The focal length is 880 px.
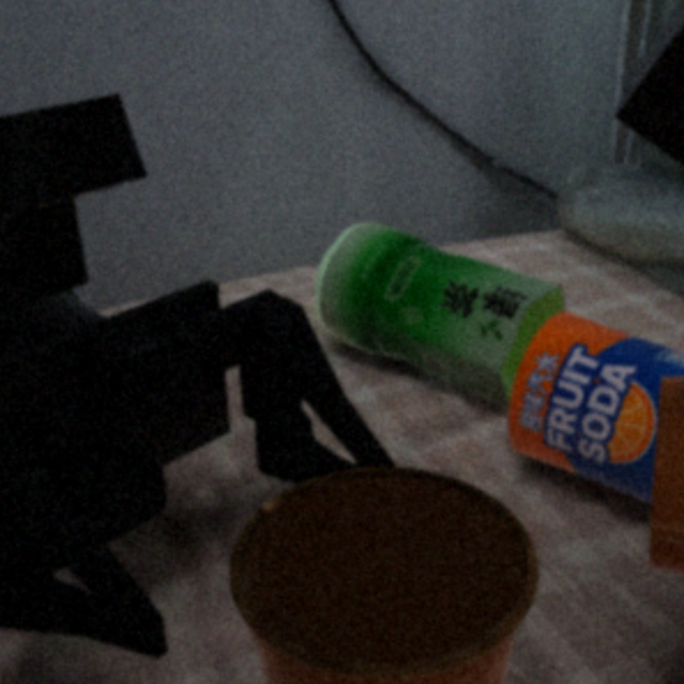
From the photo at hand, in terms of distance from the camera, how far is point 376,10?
23.69 inches

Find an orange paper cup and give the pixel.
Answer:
[374, 611]

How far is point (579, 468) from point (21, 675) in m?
0.224

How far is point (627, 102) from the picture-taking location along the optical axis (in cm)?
17.5

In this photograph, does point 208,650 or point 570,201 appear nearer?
point 208,650

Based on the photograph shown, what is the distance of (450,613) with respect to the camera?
25.2cm

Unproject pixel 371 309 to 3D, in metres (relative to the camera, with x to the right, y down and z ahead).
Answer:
(0.016, -0.016, 0.447)

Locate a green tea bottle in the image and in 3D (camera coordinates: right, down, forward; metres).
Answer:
[371, 289], at (0.015, -0.026, 0.445)

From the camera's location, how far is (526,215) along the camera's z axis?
2.333ft

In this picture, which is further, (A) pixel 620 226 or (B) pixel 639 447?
(A) pixel 620 226

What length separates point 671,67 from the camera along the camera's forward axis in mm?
170

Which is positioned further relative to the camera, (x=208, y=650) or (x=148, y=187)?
(x=148, y=187)

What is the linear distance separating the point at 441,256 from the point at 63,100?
0.270 metres

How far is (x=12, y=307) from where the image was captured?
0.310 metres

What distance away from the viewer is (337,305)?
45.7 centimetres

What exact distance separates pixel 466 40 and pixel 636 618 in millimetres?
452

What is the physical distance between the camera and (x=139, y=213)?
604 millimetres

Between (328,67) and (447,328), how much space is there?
26.3 centimetres

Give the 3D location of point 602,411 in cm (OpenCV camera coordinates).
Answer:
(10.2, 2.7, 33.8)
